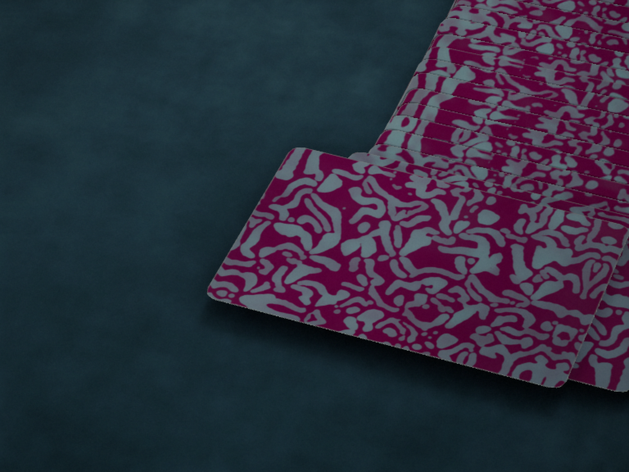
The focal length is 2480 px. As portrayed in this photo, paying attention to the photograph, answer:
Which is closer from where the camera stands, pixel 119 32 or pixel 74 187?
pixel 74 187

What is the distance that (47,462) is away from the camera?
21.69 inches

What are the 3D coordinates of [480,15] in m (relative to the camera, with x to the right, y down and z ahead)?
(0.044, -0.059, 0.666)

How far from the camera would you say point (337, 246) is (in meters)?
0.592

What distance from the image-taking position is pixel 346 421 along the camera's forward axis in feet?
1.836

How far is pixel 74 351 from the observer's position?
577 millimetres

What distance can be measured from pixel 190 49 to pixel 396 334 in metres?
0.128

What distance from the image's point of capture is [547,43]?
657 mm

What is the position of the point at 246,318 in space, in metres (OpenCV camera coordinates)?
(-0.016, 0.019, 0.585)

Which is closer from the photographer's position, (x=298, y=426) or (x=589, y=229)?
(x=298, y=426)

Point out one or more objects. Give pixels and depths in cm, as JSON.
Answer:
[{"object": "pink patterned sheet", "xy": [463, 277], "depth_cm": 58.4}]

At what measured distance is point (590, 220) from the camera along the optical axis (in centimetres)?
59.8

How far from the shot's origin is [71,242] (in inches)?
23.81

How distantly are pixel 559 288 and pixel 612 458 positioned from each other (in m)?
0.048

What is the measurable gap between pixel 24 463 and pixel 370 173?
0.389 ft

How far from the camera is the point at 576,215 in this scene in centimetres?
59.9

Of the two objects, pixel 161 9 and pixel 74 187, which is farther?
pixel 161 9

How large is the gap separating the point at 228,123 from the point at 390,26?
0.059 meters
